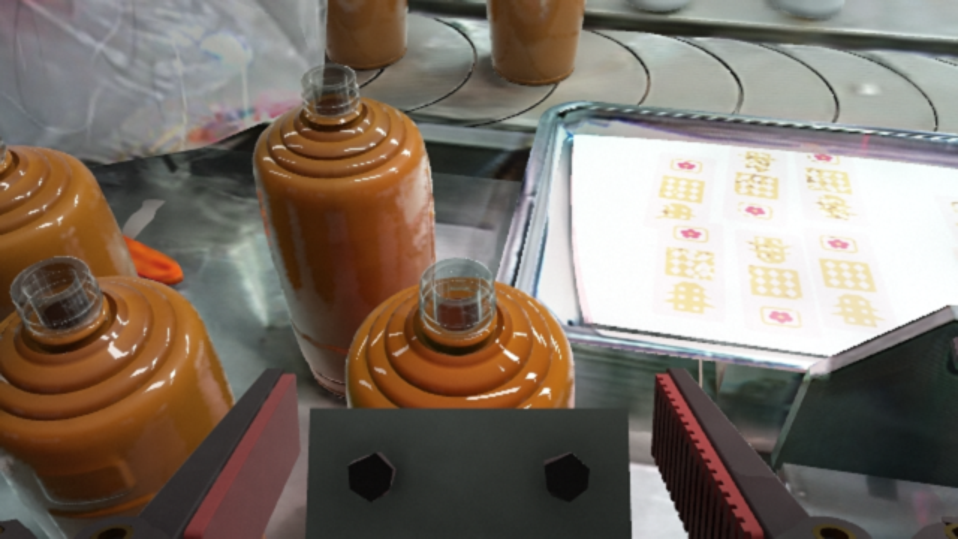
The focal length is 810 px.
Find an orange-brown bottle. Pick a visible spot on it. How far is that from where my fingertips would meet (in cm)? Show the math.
Where the fingertips would meet: pixel (475, 390), depth ≈ 21.4 cm
Orange-brown bottle: pixel (312, 181), depth ≈ 36.7 cm
Forward = object depth - fingertip depth = 36.7 - 21.4 = 15.3 cm
Right of the fingertips ≈ -7.5 cm
Down from the fingertips ≈ -7.1 cm
Total distance = √(forward² + right² + down²) = √(15.3² + (-7.5)² + (-7.1)²) = 18.5 cm
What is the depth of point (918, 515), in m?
0.40
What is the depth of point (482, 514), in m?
0.07
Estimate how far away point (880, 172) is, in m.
0.56
